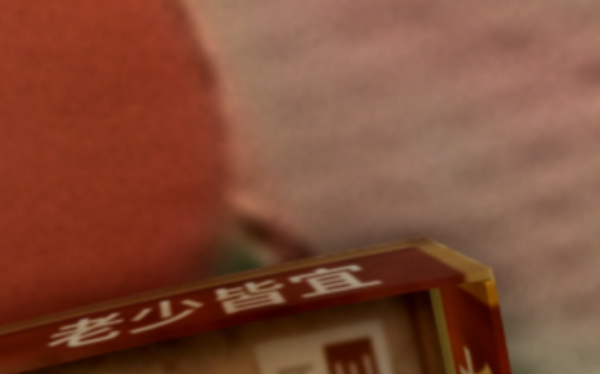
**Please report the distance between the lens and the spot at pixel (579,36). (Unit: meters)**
0.110

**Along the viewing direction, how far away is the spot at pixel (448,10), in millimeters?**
107

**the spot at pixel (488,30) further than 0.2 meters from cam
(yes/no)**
No.

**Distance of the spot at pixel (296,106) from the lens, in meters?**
0.106

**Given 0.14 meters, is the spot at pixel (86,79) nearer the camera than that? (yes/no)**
Yes.

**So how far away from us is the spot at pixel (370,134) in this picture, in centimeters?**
10.8

